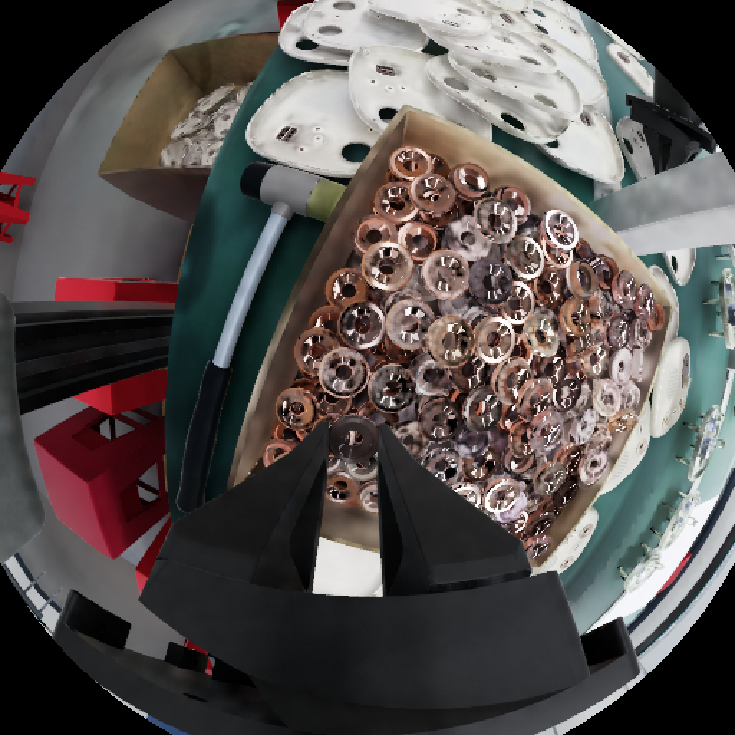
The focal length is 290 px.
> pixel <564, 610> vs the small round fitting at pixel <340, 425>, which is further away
the small round fitting at pixel <340, 425>
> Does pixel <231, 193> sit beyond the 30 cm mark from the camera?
no
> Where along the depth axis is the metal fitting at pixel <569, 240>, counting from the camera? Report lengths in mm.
99 mm
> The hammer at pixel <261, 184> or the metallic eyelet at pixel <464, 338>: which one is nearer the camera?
the metallic eyelet
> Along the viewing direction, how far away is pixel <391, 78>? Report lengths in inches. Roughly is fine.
5 in
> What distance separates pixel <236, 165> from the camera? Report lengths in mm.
154 mm
